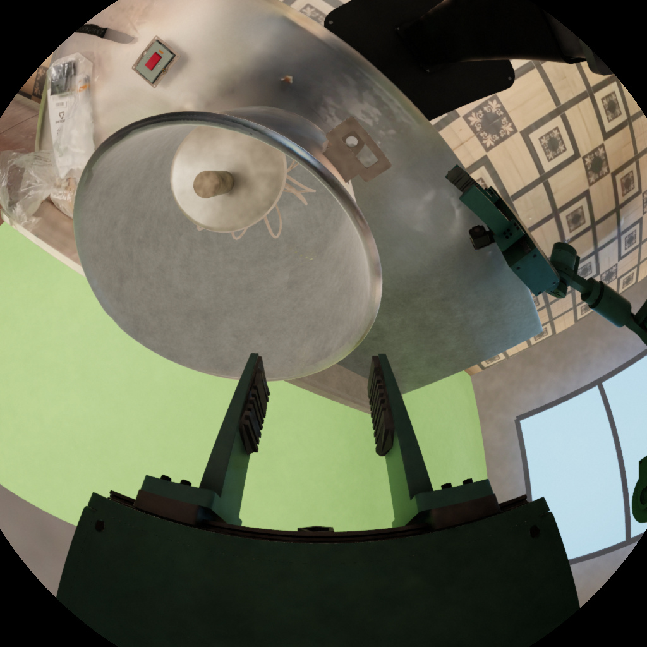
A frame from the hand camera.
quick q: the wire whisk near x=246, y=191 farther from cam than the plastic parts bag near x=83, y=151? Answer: No
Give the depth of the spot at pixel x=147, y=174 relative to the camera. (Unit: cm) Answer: Its depth is about 26.5 centimeters.
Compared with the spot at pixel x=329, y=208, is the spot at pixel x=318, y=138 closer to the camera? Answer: Yes
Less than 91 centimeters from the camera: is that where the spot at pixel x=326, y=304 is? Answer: Yes
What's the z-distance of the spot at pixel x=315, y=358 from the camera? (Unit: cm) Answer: I'd estimate 34.2 centimeters.
